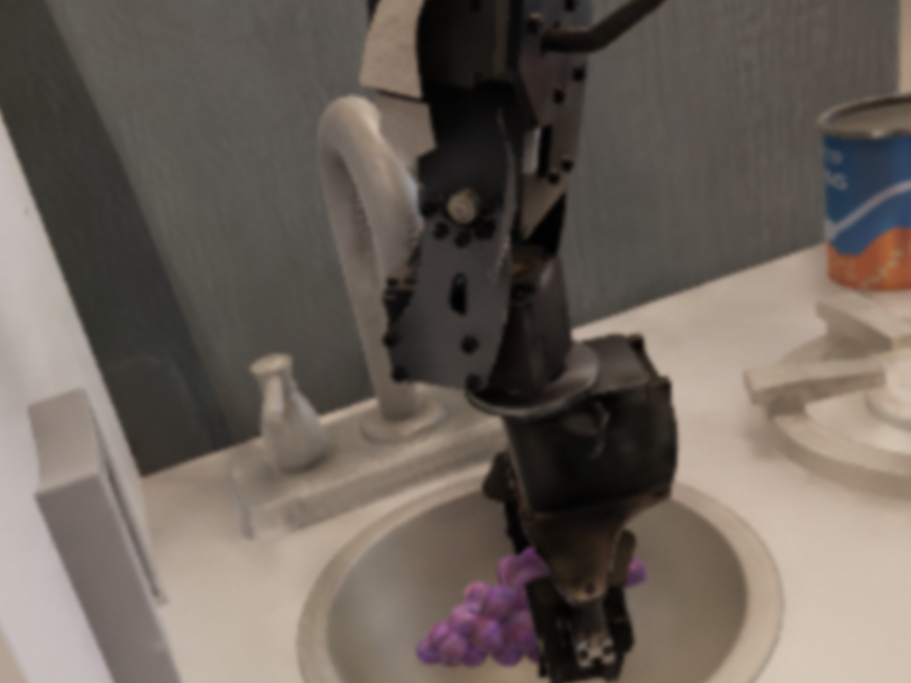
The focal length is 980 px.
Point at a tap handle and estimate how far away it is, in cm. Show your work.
Pixel: (291, 453)
Endpoints: (277, 354), (301, 473)
Size in the image = sqrt((301 - 277)^2 + (473 - 354)^2) = 121 px
Real size: about 5.2 cm
Distance = focal length * real size / size in the image = 980 * 5.2 / 121 = 42.1 cm
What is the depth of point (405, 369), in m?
0.281
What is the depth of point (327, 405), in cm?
56.2
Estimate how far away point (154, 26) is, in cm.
45.4
